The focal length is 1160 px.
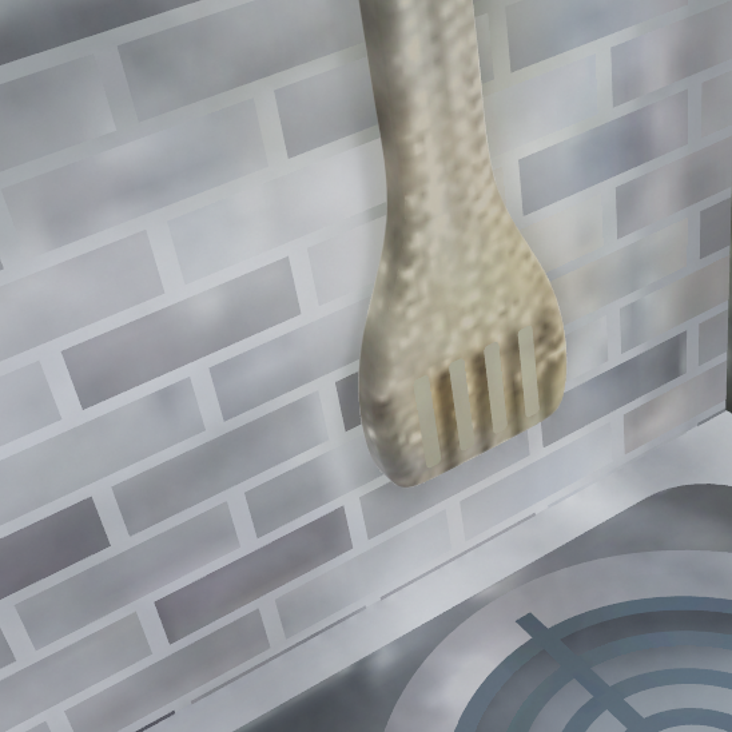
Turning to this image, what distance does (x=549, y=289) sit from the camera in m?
0.224

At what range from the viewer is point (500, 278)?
0.707 feet

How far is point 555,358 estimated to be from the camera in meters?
0.232

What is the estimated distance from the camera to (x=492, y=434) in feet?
0.762

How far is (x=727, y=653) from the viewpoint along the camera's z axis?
223mm

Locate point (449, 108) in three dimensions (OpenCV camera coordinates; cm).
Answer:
(1.4, -4.3, 19.4)

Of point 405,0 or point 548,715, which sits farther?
point 548,715

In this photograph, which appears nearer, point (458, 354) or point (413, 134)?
point (413, 134)

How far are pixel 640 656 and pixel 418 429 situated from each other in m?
0.063

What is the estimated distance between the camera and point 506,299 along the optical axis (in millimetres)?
219

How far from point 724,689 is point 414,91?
0.124 meters

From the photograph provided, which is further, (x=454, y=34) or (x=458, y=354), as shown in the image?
(x=458, y=354)

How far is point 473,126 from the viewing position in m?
0.198

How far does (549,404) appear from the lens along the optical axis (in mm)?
237

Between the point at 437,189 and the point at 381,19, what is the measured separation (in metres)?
0.031

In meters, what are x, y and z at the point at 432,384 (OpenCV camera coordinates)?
(0.012, 0.003, 0.218)

